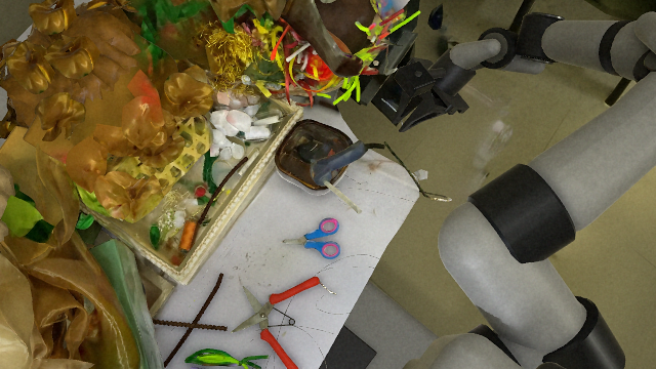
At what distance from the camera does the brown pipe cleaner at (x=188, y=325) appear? Around 1.2 m
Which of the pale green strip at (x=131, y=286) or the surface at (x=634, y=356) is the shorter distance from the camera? The pale green strip at (x=131, y=286)
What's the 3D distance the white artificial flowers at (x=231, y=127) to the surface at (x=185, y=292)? Around 0.3 m
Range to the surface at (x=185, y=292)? Around 1.2 m
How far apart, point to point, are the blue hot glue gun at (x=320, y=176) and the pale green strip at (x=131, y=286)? Around 0.4 m
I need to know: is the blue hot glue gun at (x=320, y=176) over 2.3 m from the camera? No
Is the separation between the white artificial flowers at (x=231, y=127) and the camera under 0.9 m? No
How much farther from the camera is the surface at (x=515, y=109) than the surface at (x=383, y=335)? Around 0.4 m
